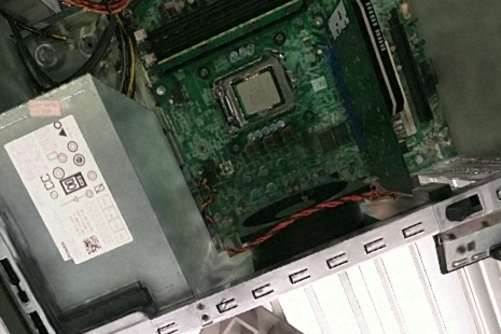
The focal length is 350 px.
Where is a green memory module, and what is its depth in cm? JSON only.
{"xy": [198, 47], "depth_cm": 29.7}
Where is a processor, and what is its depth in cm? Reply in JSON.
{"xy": [256, 95], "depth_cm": 31.8}
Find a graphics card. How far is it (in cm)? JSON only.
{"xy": [351, 31], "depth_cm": 25.9}
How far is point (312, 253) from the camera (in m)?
0.195
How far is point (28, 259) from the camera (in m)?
0.207
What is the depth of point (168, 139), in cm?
34.0
